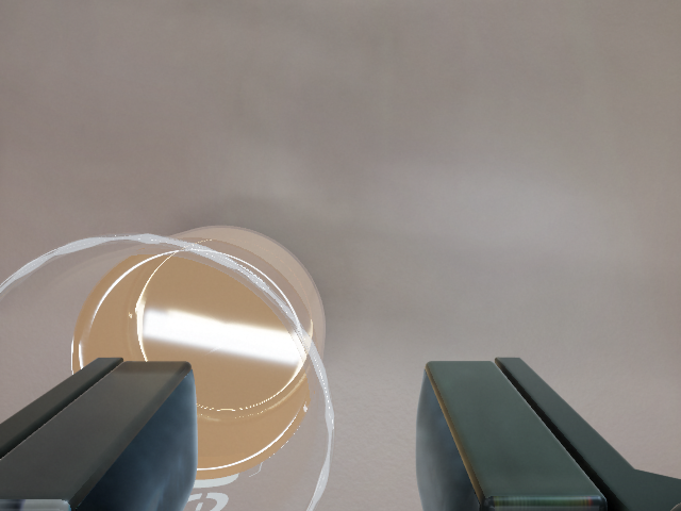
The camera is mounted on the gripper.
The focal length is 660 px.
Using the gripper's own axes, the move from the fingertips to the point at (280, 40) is 1.5 cm left, 8.4 cm up and 12.4 cm forward.
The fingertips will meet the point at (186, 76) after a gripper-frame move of 4.6 cm left, 7.3 cm up and 12.4 cm forward.
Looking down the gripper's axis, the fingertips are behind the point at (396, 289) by 12.4 cm.
